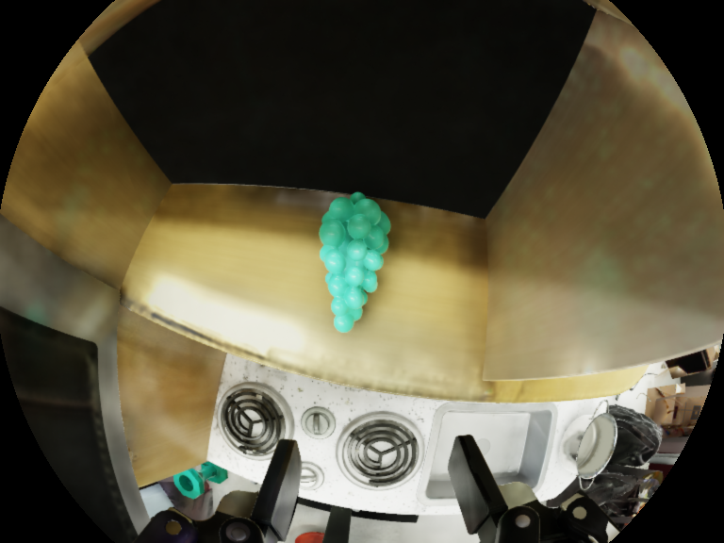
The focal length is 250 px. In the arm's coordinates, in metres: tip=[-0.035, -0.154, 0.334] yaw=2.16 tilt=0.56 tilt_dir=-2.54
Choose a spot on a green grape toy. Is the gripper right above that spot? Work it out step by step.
Green grape toy: at (354, 232)
Going straight down, the gripper lands at: (367, 394)
Error right in the picture ≈ -0.008 m
Error up in the picture ≈ 0.102 m
Picture right, in the arm's axes = (cos(yaw), sin(yaw)) = (cos(2.16), sin(2.16)) = (-0.556, 0.831)
Picture up, in the arm's axes = (-sin(yaw), cos(yaw)) = (-0.831, -0.556)
Move = error right × picture right + error up × picture up = -0.008 × (-0.556, 0.831) + 0.102 × (-0.831, -0.556) = (-0.080, -0.063) m
Target = tip + move = (-0.035, -0.154) + (-0.080, -0.063) = (-0.115, -0.217) m
Distance to move = √((-0.080)² + (-0.063)²) = 0.102 m
Lined up (within 0.02 m)? 0.102 ≥ 0.02, so no
